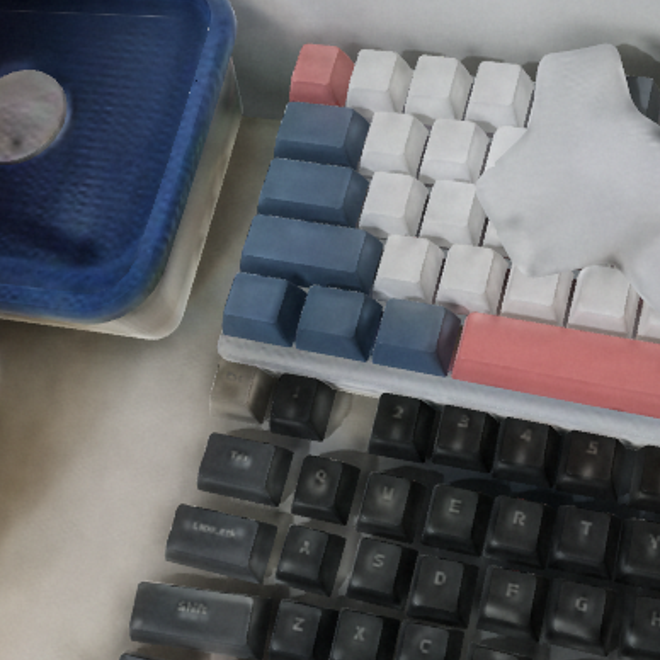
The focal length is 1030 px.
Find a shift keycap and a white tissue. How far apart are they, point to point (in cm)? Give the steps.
Shift keycap: pixel (221, 620), depth: about 29.7 cm
White tissue: pixel (620, 204), depth: about 28.2 cm
Difference across the image: about 16.1 cm
Depth difference = 29.7 - 28.2 = 1.5 cm
Distance = sqrt(difference across the image^2 + depth difference^2) = sqrt(16.1^2 + 1.5^2) = 16.2 cm
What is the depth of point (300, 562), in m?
0.298
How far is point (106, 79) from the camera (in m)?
0.322
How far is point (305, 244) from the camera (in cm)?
30.8
